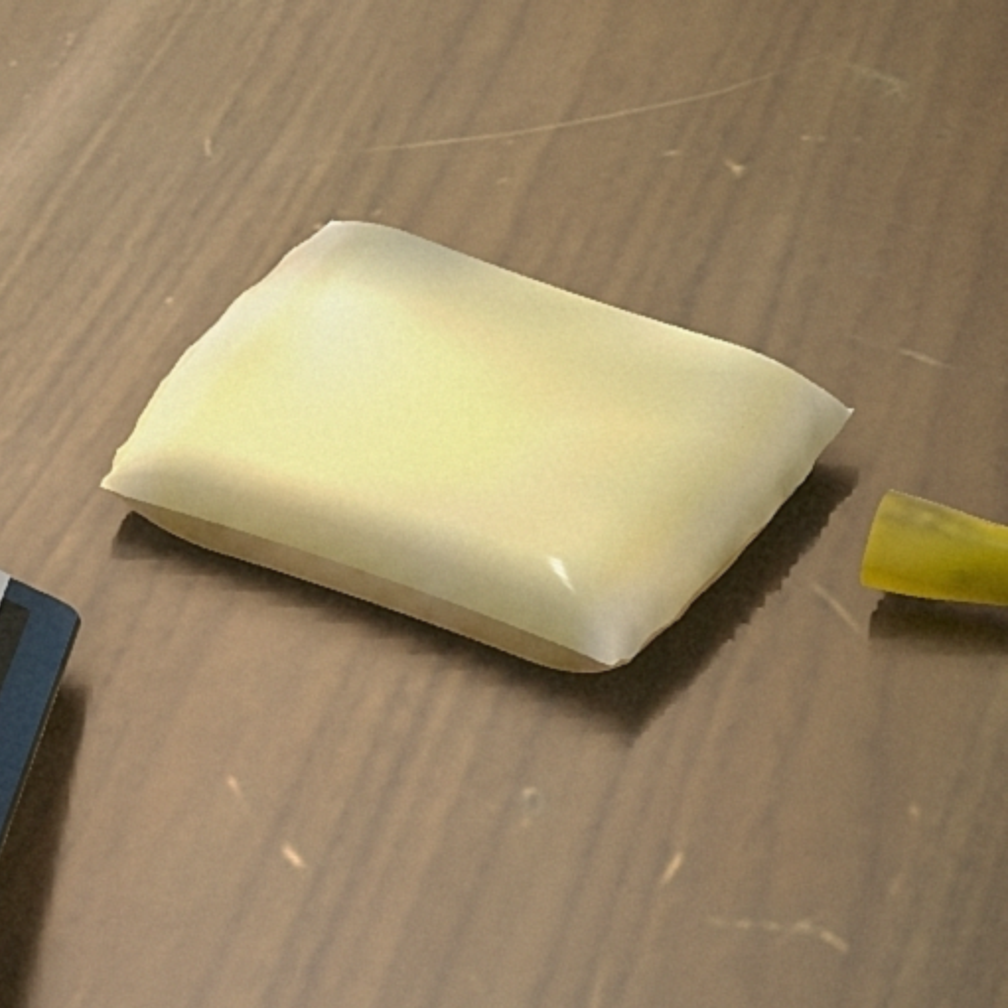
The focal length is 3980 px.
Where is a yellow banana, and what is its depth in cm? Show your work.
Position in the image: (965, 567)
Edge pixels: (931, 597), (951, 509)
Size in the image = sqrt((951 - 931)^2 + (597 - 509)^2) = 90 px
Actual size ≈ 1.3 cm
Distance from the camera = focal length * actual size / size in the image = 3980 * 1.3 / 90 = 57.5 cm
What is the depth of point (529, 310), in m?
0.639
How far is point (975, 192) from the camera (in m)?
0.689
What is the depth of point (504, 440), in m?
0.611
